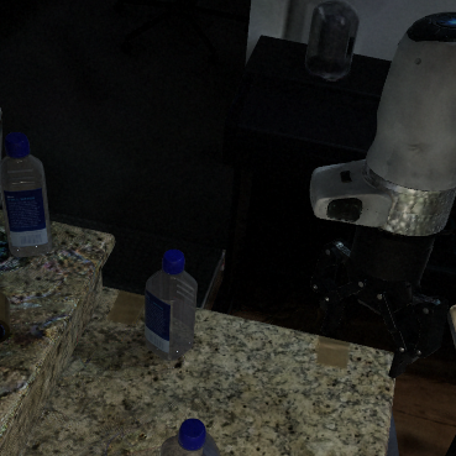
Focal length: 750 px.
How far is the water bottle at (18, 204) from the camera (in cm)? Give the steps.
Real size ≈ 6.1 cm
Edge pixels: (2, 207), (48, 201)
Size in the image = √((48 − 2)² + (207 − 201)²) = 46 px
Distance from the camera = focal length × real size ÷ size in the image = 750 × 6.1 ÷ 46 = 99.5 cm
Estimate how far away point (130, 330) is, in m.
1.16
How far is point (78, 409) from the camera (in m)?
1.04
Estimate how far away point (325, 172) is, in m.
0.70
